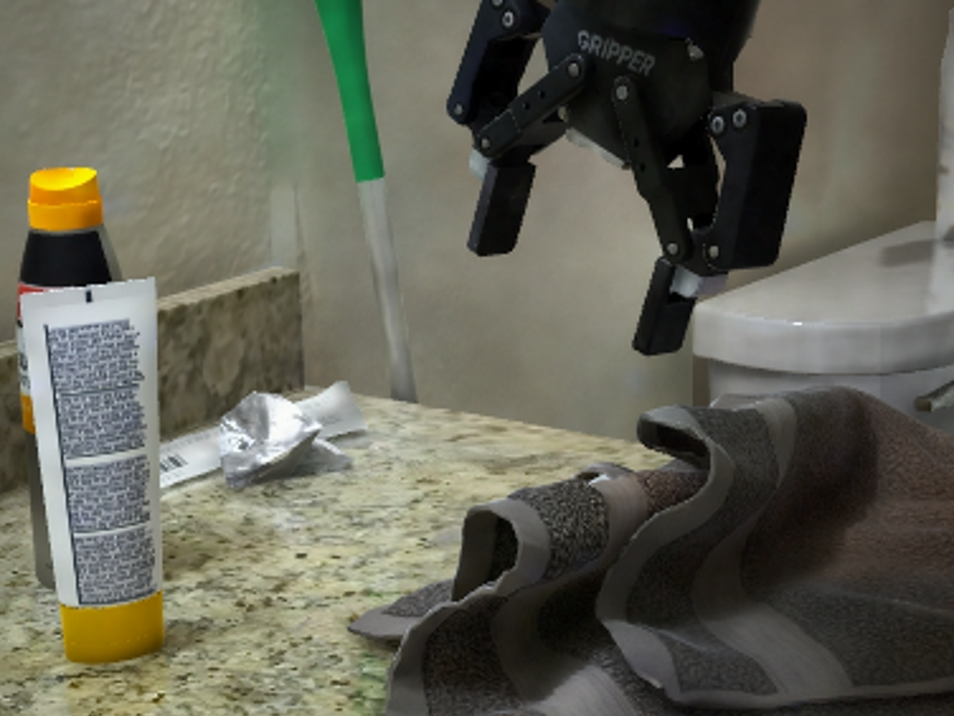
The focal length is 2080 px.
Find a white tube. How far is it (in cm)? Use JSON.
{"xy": [77, 387], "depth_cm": 86.8}
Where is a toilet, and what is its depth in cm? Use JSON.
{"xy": [879, 321], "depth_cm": 162.0}
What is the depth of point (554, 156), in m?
1.559
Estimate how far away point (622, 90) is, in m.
0.738
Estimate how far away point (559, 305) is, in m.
1.592
